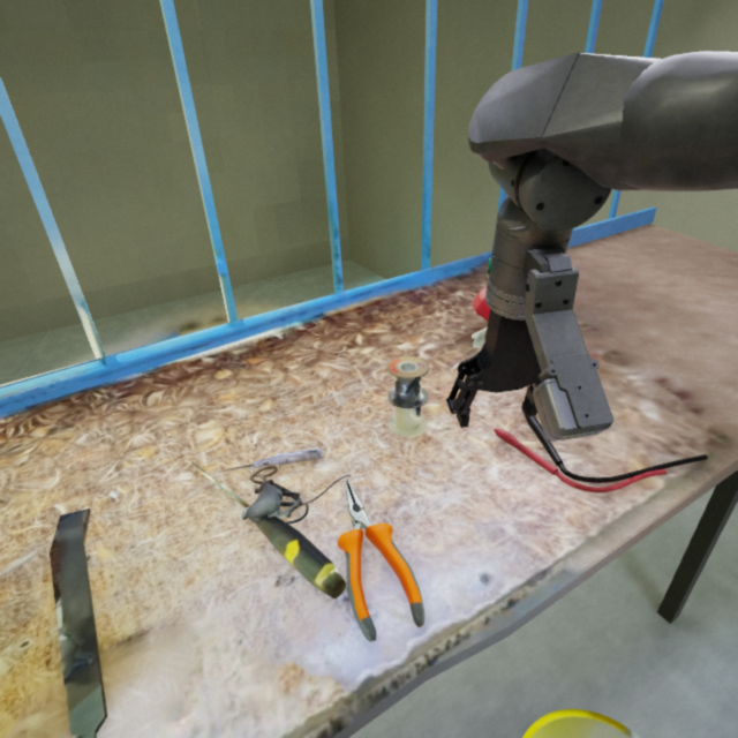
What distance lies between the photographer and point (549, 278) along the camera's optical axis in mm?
342

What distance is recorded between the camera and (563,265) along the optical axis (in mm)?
342

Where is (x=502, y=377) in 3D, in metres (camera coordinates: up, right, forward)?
(-0.008, 0.128, 0.464)

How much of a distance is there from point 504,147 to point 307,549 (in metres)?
0.374

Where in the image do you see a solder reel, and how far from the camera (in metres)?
(403,370), 0.595 metres

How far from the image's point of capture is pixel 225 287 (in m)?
0.815

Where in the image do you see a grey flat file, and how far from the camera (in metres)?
(82, 679), 0.386 metres

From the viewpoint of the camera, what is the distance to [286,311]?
879 millimetres

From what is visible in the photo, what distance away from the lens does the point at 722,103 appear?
222 millimetres

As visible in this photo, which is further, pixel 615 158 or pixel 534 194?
pixel 534 194

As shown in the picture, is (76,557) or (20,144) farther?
(20,144)

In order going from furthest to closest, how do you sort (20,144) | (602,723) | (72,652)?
(602,723), (20,144), (72,652)

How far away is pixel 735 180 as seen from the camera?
236mm

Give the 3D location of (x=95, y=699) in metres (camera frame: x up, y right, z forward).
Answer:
(-0.255, -0.212, 0.373)

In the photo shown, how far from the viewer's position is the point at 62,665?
39.6 centimetres

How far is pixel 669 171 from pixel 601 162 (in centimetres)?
3.6

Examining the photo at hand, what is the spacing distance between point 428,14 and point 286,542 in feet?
2.793

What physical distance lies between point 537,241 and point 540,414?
0.126 m

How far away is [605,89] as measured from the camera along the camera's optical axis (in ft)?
0.861

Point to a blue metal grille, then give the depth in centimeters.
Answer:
(328, 307), 92.3 centimeters
